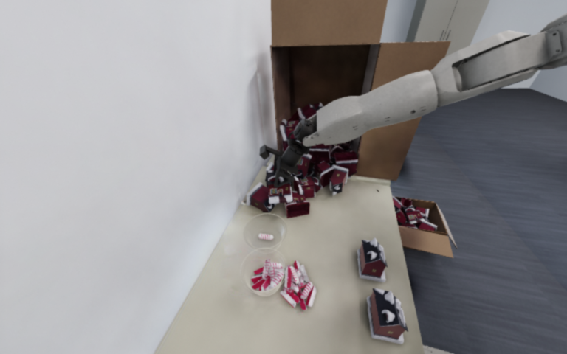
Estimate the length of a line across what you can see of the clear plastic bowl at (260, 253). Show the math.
Physical span ≈ 12.7 cm
Edge pixels: (252, 292), (274, 249)
Apparent span = √((274 - 252)² + (292 - 249)²) = 48 px
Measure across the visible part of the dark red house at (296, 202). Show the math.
Physical span ≈ 9.7 cm
Edge pixels: (294, 191), (299, 215)
Apparent span = √((299 - 294)² + (215 - 191)²) = 25 px
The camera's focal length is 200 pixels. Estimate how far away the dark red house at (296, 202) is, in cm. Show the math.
Distance = focal length × physical span / apparent span = 200 × 9.7 / 25 = 77.6 cm
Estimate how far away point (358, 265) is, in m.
0.619
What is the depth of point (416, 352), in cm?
45.8
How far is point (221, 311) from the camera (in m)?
0.539
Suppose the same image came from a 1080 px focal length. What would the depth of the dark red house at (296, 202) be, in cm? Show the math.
Distance = focal length × physical span / apparent span = 1080 × 9.7 / 25 = 419.0 cm
